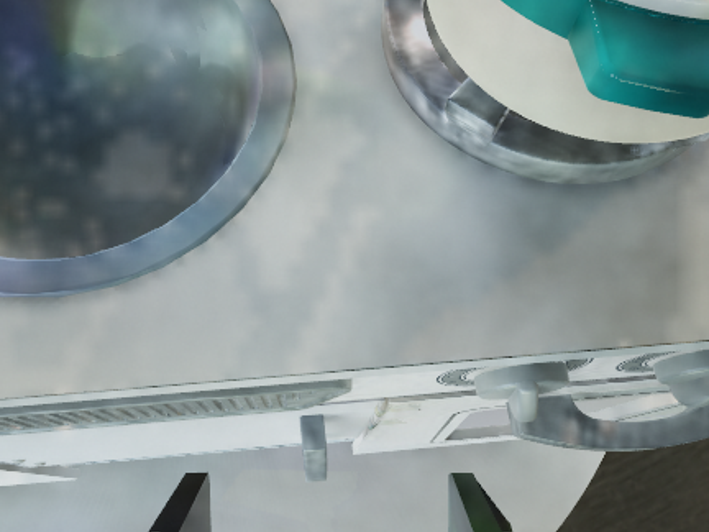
* **Euclidean distance the point at <63, 107> to the round cream container at <550, 10>:** 0.227 m
* **relative depth the point at <7, 96> wrt the round cream container at <550, 10>:** 0.119 m
* **direct distance the point at <283, 53>–the point at <394, 263>:** 0.092 m
* **the point at <299, 55> distance from the point at <627, 348>:** 0.154 m
* **estimated depth of the point at <91, 291>:** 0.191 m
* **the point at <283, 53> z-depth:** 0.228 m
* **depth of the point at <627, 348>:** 0.196 m
